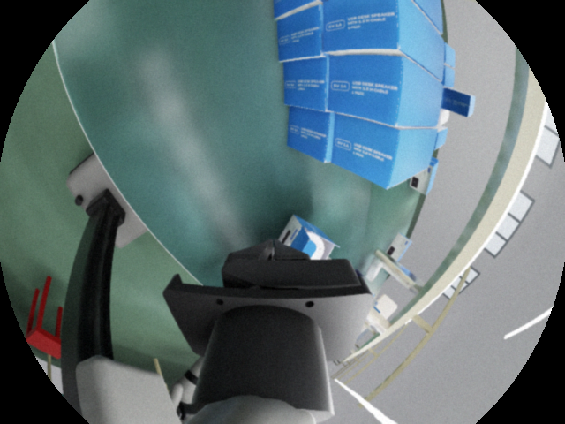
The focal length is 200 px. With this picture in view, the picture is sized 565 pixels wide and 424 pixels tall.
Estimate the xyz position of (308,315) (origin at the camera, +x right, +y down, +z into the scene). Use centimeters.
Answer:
(1.2, 4.8, 8.2)

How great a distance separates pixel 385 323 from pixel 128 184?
1.05 metres

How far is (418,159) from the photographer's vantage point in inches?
10.08

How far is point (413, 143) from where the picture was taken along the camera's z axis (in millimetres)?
222

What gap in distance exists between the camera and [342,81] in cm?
20.8

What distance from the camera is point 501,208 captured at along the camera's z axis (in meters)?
0.17

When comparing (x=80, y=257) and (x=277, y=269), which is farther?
(x=80, y=257)

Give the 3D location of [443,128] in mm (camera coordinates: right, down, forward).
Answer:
(703, -364, 605)

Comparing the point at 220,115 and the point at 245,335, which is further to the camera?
the point at 220,115

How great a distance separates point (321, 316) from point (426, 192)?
1.02 m

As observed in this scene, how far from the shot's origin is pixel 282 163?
1.292 feet

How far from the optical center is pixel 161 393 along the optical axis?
0.20 meters

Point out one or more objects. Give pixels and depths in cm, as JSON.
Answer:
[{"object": "box", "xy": [458, 105], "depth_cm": 42.5}]

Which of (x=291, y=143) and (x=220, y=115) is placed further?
(x=291, y=143)

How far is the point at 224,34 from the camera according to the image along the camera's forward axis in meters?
0.20

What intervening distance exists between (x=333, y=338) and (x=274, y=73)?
363 millimetres

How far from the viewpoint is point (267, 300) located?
78 mm

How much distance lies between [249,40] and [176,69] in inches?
4.85
